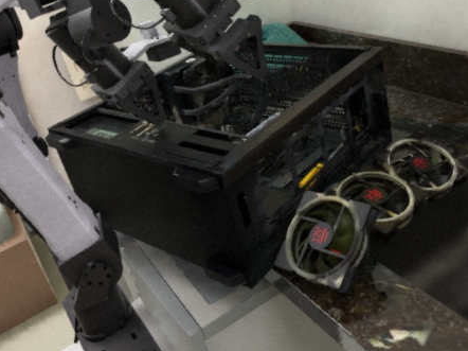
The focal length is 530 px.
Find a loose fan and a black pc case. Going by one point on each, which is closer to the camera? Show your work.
Loose fan: at (446, 177), depth ≈ 89.1 cm
Black pc case: at (156, 181), depth ≈ 75.9 cm
Compare the depths: 75.9 < 89.1
Answer: black pc case
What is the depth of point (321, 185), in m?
0.887
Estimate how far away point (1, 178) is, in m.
0.580
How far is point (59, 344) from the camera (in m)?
1.980
